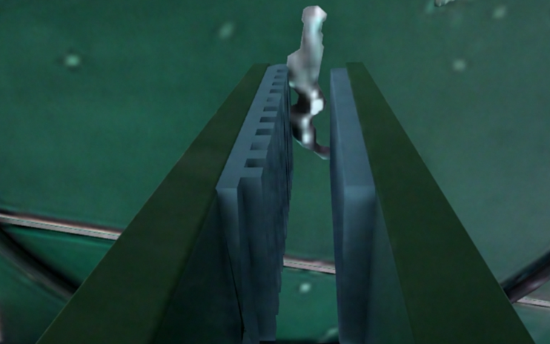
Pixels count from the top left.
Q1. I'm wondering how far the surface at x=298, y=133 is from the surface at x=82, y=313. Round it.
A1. 6 cm.

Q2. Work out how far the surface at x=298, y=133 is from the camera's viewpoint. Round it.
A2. 8 cm.

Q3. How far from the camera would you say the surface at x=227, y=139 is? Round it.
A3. 5 cm.

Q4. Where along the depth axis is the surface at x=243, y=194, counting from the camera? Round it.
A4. 4 cm.

